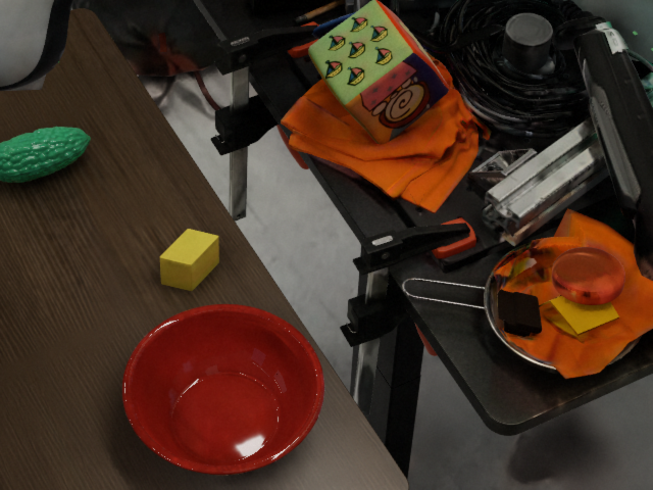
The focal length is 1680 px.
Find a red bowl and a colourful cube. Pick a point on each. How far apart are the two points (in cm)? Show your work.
Red bowl: at (230, 391), depth ≈ 137.9 cm
Colourful cube: at (402, 87), depth ≈ 143.1 cm
Offset in the image plane ≈ 29.2 cm
Depth offset = 143.1 - 137.9 = 5.2 cm
Total distance = √(offset in the image plane² + depth offset²) = √(29.2² + 5.2²) = 29.7 cm
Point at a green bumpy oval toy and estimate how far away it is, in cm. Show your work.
Position in the image: (48, 142)
Edge pixels: (36, 129), (50, 174)
Size in the image = √((50 - 36)² + (174 - 129)²) = 47 px
Physical size ≈ 4.2 cm
Depth = focal length · physical size / size in the image = 1680 · 4.2 / 47 = 150.1 cm
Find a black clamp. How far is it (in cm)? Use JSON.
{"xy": [374, 307], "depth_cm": 143.4}
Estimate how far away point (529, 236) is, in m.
1.442
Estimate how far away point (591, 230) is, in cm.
140.5
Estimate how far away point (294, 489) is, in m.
1.329
